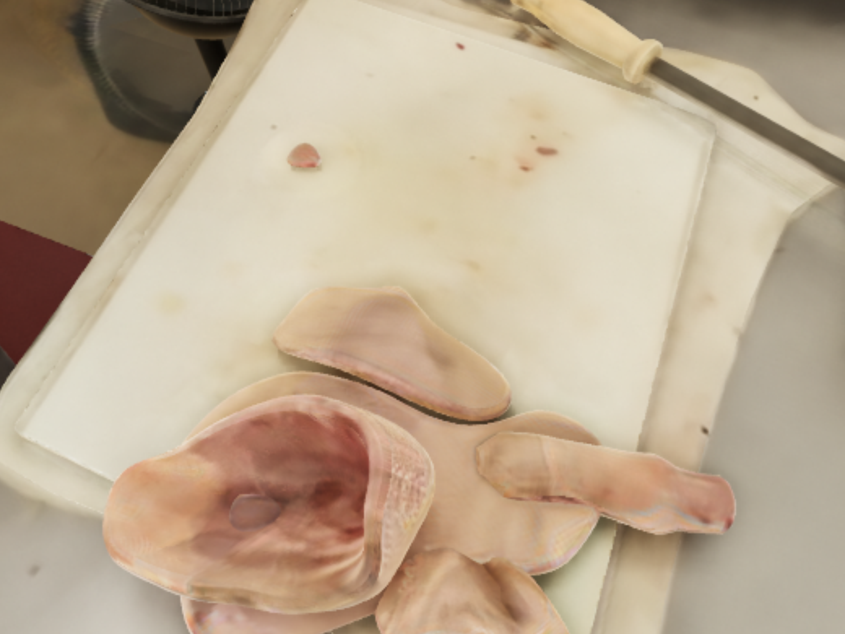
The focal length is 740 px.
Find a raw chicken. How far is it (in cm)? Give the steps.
Location: (322, 325)
Edges: (298, 302), (510, 385)
Span in the image = sqrt((510 - 298)^2 + (385 - 302)^2) = 228 px
True span ≈ 11.3 cm
Depth = focal length * true span / span in the image = 740 * 11.3 / 228 = 36.7 cm
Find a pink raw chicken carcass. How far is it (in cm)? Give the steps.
Location: (283, 569)
Edges: (117, 563), (579, 422)
Span in the image = sqrt((579 - 117)^2 + (563 - 422)^2) = 483 px
True span ≈ 21.7 cm
Depth = focal length * true span / span in the image = 740 * 21.7 / 483 = 33.2 cm
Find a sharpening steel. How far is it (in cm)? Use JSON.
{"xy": [641, 60], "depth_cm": 46.3}
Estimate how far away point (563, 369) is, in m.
0.39
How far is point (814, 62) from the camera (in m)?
0.51
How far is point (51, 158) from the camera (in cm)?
160.4
